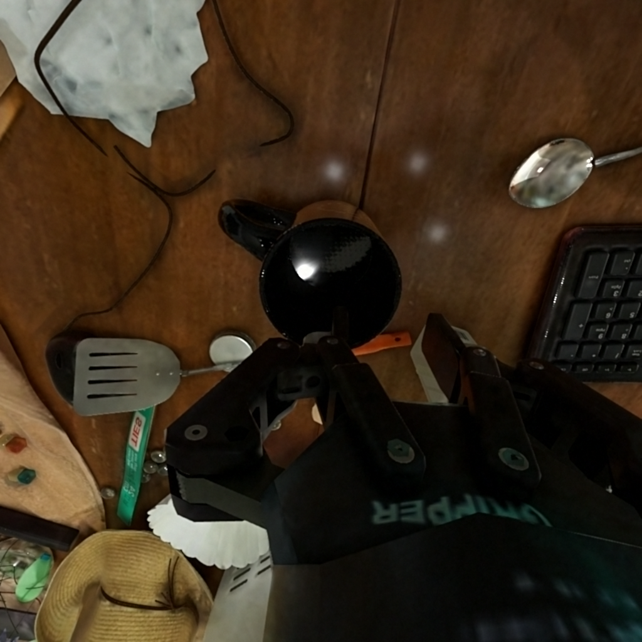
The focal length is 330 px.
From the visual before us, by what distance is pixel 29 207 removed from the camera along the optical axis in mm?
268

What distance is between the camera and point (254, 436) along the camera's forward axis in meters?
0.079

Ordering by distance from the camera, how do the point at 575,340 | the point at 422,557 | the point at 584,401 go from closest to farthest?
the point at 422,557, the point at 584,401, the point at 575,340

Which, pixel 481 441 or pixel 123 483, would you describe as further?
pixel 123 483

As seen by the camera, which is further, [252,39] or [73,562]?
[73,562]

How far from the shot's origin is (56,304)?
307mm

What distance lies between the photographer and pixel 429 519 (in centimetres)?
6.5

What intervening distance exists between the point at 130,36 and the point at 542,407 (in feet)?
0.995

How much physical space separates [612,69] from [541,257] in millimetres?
127

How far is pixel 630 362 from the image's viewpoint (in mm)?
290

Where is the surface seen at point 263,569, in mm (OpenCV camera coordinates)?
(-61, 262, 343)

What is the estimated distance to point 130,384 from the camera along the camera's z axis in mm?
301

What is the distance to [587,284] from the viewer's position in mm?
260

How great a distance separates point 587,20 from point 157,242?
339mm

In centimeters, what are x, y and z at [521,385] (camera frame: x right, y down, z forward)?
(7.2, 2.3, 11.7)

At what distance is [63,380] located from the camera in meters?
0.305

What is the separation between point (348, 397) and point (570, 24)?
0.283 m

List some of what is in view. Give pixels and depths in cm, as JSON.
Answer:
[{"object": "dark string", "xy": [65, 13], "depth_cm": 16.6}, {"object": "green packet", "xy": [133, 464], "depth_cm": 37.3}, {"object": "black cup", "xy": [328, 249], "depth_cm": 26.9}, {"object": "slotted spatula", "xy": [156, 379], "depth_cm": 30.8}]
